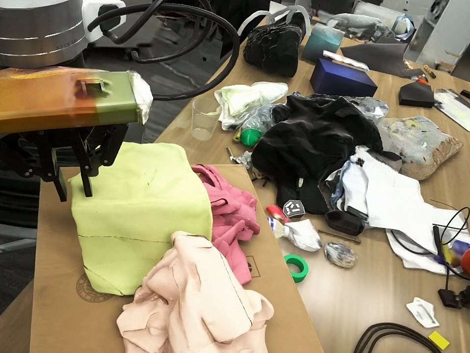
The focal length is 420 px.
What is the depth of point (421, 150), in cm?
143.6
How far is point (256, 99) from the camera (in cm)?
138.3
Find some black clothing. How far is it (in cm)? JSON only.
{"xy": [315, 135], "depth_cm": 124.9}
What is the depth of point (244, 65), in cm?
170.6
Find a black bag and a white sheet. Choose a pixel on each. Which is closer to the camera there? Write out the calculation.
Black bag: at (271, 42), depth ≈ 159.3 cm
White sheet: at (397, 214), depth ≈ 115.5 cm
Compare the depths: 115.5 < 159.3
Answer: white sheet
